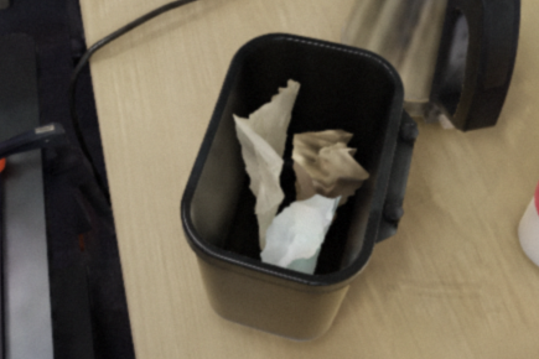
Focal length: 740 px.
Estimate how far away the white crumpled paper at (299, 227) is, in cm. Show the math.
True size ≈ 3.9 cm
Edge pixels: (274, 218), (324, 237)
Size in pixels = sqrt((324 - 274)^2 + (237 - 218)^2) = 53 px
Depth = focal length * true size / size in pixels = 740 * 3.9 / 53 = 54.5 cm
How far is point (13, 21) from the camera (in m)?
1.918
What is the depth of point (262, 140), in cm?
51.8
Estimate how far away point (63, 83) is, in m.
1.797
